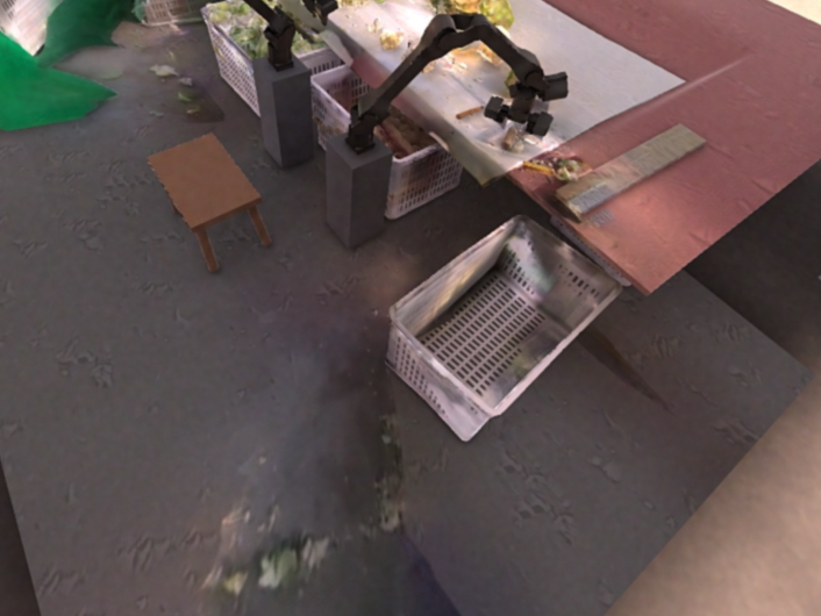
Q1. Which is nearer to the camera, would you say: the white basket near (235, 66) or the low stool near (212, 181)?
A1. the low stool

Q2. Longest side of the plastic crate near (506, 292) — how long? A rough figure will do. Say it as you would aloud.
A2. fifty-eight centimetres

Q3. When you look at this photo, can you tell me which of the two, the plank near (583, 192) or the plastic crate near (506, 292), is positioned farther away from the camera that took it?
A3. the plastic crate

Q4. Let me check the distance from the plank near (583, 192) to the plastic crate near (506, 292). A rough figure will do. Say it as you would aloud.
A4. thirty-nine centimetres

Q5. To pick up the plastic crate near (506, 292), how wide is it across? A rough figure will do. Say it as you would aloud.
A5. thirty-four centimetres

